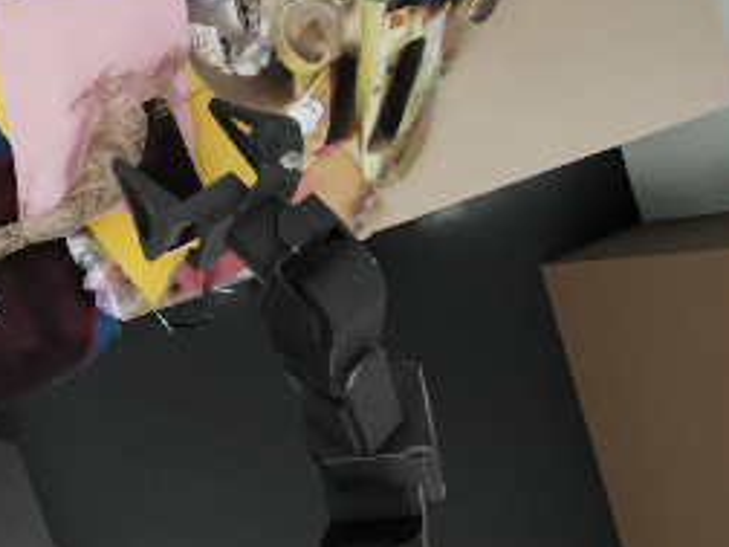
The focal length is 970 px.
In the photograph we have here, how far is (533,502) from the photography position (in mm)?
2352

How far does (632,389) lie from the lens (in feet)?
7.71

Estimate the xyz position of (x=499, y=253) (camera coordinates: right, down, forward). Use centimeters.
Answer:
(29.6, -5.2, 234.8)

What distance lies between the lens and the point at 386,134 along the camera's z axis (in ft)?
3.80

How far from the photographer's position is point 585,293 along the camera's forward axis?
7.738 feet

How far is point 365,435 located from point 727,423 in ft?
5.22

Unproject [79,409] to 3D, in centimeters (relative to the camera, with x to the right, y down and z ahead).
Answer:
(-50.4, 24.2, 167.2)

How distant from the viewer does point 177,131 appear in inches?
37.00

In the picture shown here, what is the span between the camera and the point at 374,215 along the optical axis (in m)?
1.14

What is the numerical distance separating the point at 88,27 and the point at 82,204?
18.6 cm

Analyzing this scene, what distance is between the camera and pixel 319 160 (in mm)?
1094

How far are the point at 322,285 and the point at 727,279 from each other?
1.60 metres

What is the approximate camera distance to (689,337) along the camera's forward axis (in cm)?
220.0
